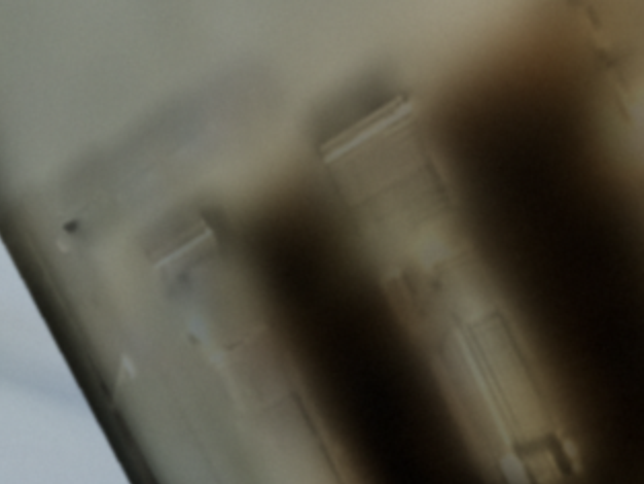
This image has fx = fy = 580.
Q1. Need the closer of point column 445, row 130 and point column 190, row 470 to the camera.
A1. point column 445, row 130

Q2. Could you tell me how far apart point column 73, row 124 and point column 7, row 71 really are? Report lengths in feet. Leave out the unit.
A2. 0.7

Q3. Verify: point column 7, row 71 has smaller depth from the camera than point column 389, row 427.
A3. no

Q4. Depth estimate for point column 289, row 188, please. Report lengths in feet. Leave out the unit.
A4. 3.9

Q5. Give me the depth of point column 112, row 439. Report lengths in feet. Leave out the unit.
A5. 5.2

